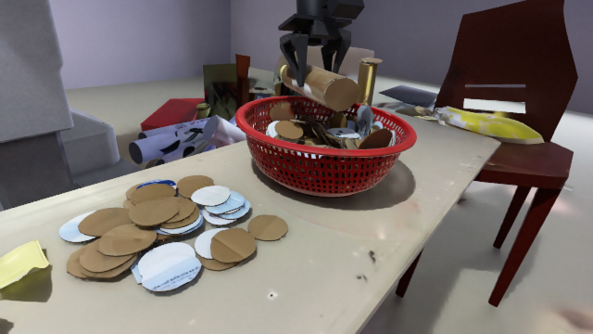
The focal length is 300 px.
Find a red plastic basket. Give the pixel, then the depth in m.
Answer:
(246, 127), 0.424 m

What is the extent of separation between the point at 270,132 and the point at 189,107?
1230mm

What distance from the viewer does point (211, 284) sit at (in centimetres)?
29.7

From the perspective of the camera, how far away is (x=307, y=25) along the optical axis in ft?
1.581

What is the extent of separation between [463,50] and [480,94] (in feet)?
0.520

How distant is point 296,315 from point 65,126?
60.8cm

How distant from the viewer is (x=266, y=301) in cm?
28.6

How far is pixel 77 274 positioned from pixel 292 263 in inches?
8.28

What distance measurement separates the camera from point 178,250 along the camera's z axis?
326 millimetres

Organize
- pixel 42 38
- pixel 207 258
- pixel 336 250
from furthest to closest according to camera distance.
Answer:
pixel 42 38 → pixel 336 250 → pixel 207 258

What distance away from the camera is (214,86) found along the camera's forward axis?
1.750m

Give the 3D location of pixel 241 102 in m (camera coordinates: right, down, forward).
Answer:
(-0.331, -0.387, 1.796)

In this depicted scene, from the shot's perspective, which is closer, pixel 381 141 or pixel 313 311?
pixel 313 311

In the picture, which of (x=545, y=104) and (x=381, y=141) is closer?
(x=381, y=141)

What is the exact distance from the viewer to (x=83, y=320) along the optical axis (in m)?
0.252

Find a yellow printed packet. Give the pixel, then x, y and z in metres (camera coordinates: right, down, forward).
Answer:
[473, 121], at (0.499, -0.129, 0.841)

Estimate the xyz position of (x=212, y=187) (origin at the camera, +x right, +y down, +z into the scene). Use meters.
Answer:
(-0.119, 0.030, 0.424)

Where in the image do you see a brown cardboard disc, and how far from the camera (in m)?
(121,270), 0.292 m

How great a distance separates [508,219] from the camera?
1.017 m

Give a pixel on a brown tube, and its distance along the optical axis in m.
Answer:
[323,92], 0.434 m

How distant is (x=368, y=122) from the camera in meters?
0.555
